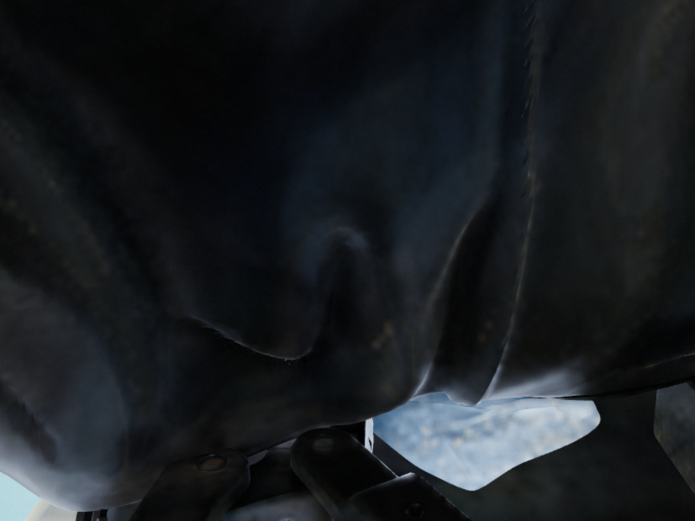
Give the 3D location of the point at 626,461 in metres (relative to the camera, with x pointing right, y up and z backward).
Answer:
(0.101, -0.073, -0.229)

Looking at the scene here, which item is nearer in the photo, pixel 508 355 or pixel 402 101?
pixel 402 101

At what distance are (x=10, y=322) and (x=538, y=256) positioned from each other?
0.203ft

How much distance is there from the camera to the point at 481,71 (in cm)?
6.5

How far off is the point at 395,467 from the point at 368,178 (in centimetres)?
17.8

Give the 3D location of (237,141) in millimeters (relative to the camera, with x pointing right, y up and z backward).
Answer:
(-12, 13, -75)

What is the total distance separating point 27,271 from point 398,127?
0.038m

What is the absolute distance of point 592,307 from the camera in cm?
10.2

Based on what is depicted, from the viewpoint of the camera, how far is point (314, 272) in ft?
0.308

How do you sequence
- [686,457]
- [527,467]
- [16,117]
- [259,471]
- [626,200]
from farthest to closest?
[527,467] > [686,457] > [259,471] > [626,200] > [16,117]

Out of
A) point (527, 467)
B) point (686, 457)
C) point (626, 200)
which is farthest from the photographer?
point (527, 467)

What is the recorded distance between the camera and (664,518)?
0.209 m

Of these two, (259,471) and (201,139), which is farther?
(259,471)

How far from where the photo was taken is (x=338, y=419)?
0.122m

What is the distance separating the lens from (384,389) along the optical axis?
0.355ft

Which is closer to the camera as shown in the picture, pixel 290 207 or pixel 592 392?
pixel 290 207

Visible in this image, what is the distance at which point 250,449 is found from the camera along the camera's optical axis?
121mm

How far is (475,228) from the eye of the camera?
0.288 ft

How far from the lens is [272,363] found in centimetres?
11.2

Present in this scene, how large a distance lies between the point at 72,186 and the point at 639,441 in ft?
0.724

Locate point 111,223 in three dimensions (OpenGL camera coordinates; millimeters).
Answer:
(-30, 5, -88)

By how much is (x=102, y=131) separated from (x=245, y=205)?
1.7 centimetres

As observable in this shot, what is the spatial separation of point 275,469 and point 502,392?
0.141 ft
